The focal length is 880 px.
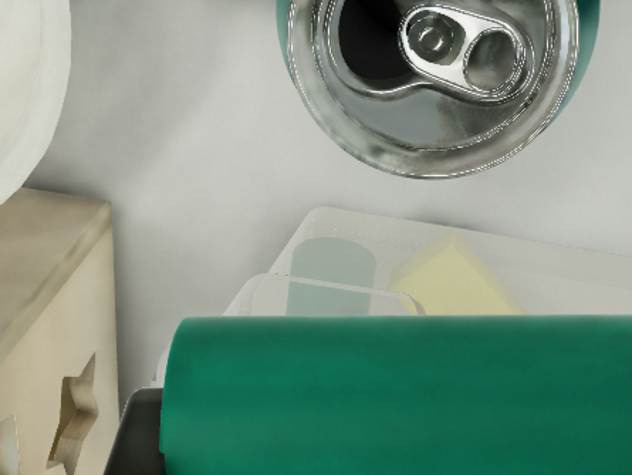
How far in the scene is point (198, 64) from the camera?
11.83 inches

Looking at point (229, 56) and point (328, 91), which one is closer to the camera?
point (328, 91)

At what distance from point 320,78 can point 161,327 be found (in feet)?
0.668

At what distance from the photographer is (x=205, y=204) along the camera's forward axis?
32.5 cm

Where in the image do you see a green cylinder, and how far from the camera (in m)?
(259,410), 0.098 m

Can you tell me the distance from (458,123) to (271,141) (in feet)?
0.476

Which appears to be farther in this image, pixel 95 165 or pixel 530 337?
pixel 95 165

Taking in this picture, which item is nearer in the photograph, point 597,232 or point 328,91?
point 328,91

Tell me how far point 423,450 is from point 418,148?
0.300 ft

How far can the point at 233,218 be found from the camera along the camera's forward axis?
1.070ft

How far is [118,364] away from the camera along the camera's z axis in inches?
14.47

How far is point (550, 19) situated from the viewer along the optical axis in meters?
0.160

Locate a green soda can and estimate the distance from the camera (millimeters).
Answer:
(473, 66), 166 millimeters

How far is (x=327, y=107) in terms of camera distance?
0.173 m

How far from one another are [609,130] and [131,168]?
0.168m

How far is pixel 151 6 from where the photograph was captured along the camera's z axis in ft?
0.963

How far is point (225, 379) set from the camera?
10.0cm

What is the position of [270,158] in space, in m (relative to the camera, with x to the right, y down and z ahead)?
(-0.016, -0.028, 0.312)

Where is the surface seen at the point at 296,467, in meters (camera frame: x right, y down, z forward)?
(-0.002, 0.025, 0.097)
